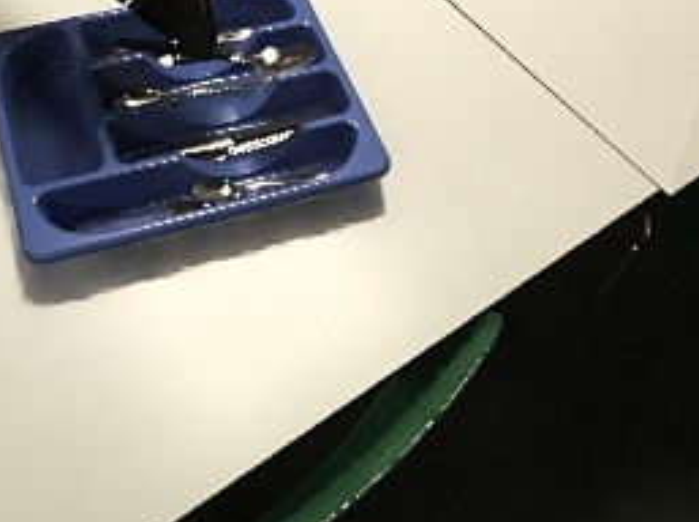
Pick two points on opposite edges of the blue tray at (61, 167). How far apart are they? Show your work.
True size: about 34.6 cm
Opposite edges: (0, 154), (347, 78)
Size in pixels = sqrt((347 - 0)^2 + (154 - 78)^2) = 355 px
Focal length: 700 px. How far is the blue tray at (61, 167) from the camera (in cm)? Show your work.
Depth = focal length * true size / size in pixels = 700 * 34.6 / 355 = 68.2 cm
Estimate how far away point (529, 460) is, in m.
1.321
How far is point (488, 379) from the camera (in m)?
1.394
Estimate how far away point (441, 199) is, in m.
0.695
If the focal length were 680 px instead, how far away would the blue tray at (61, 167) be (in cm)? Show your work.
Depth = focal length * true size / size in pixels = 680 * 34.6 / 355 = 66.3 cm
